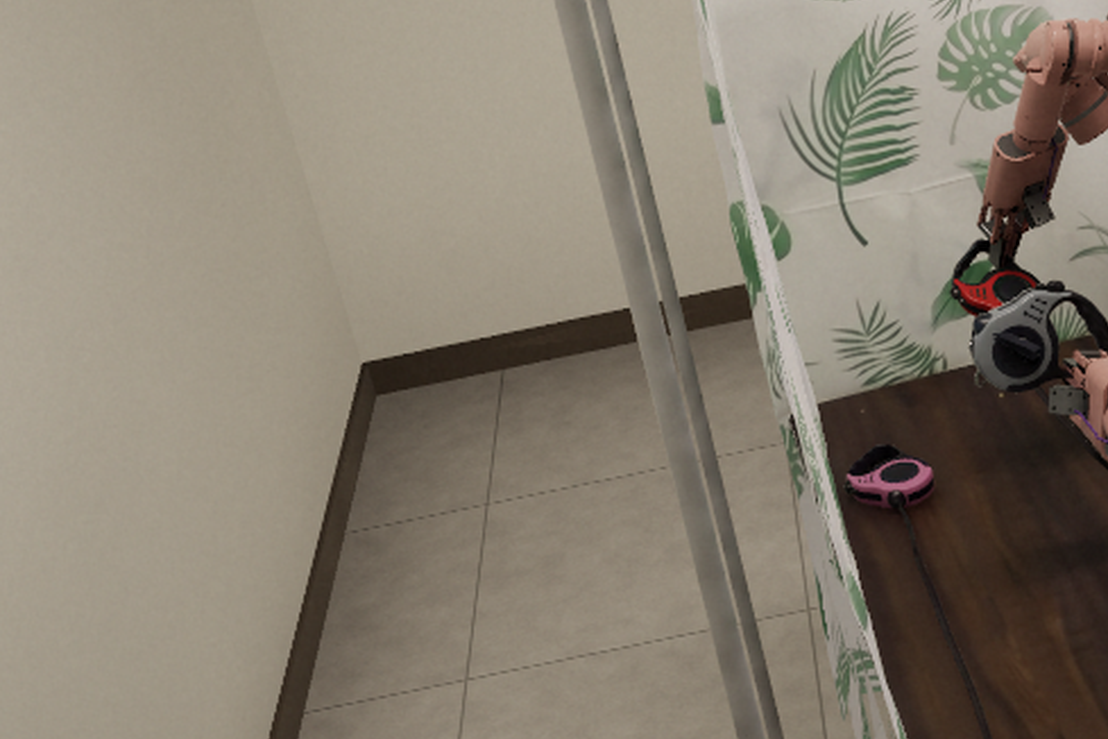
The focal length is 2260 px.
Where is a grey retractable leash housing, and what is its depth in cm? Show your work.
Pixel: (1004, 343)
Edges: (1018, 294), (1053, 378)
Span in pixels = sqrt((1053 - 1018)**2 + (378 - 294)**2) = 91 px
Physical span ~ 9.7 cm
Depth = focal length * physical span / span in pixels = 2260 * 9.7 / 91 = 240.9 cm
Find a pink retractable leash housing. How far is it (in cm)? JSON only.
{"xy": [905, 490], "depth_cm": 266.6}
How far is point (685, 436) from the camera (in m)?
1.712
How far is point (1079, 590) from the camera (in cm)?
245.3
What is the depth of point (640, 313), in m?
1.668
